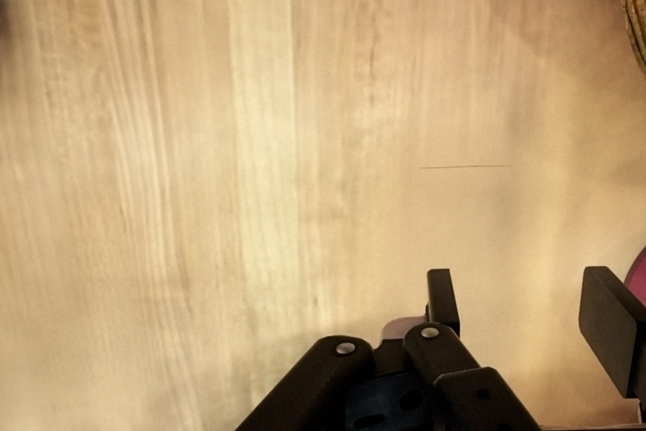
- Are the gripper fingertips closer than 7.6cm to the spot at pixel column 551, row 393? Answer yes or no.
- No.
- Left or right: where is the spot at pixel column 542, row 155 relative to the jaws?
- Right.
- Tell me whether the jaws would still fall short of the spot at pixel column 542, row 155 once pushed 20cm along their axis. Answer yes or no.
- No.
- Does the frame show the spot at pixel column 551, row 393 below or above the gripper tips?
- Below.
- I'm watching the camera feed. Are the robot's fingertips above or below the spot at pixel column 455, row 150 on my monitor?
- Below.
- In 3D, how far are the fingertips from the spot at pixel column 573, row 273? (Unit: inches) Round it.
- 5in.
